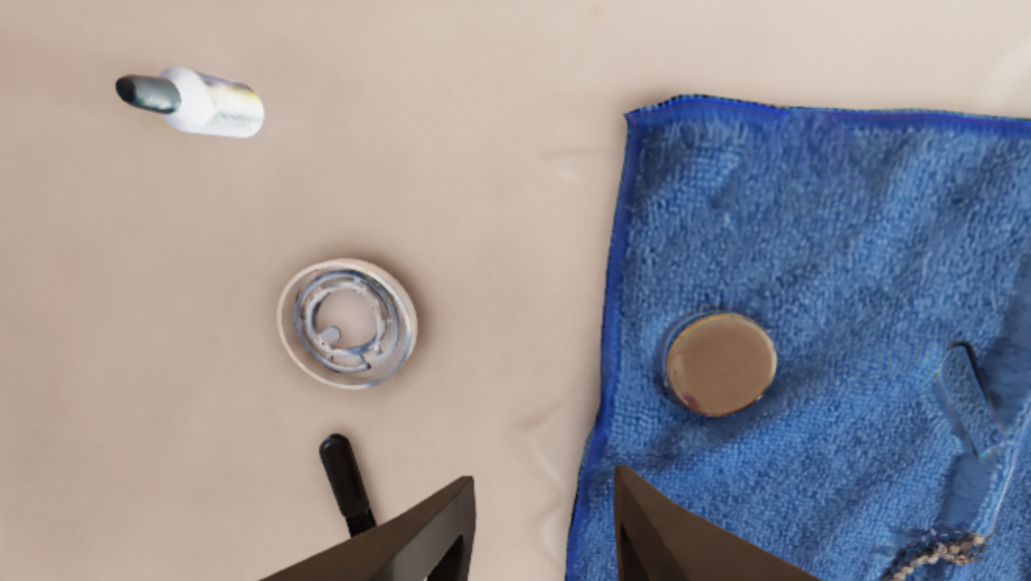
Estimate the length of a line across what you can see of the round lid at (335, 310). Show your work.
Real span ≈ 4.7 cm
Edge pixels: (298, 274), (395, 370)
Span in the image = √((395 − 298)² + (370 − 274)²) = 136 px
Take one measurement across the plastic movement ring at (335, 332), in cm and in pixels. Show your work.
Real span ≈ 3.2 cm
Edge pixels: (317, 276), (368, 352)
Span in the image = √((368 − 317)² + (352 − 276)²) = 92 px
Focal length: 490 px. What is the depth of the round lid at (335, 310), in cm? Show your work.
Depth = focal length × real span ÷ span in the image = 490 × 4.7 ÷ 136 = 16.9 cm
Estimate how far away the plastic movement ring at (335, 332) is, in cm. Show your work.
Depth = focal length × real span ÷ span in the image = 490 × 3.2 ÷ 92 = 17.0 cm
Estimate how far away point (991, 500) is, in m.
0.201
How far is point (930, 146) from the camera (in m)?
0.164
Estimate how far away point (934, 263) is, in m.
0.176
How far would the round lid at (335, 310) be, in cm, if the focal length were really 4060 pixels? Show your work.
Depth = focal length × real span ÷ span in the image = 4060 × 4.7 ÷ 136 = 140.3 cm
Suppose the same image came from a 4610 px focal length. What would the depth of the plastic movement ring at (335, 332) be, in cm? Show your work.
Depth = focal length × real span ÷ span in the image = 4610 × 3.2 ÷ 92 = 160.3 cm
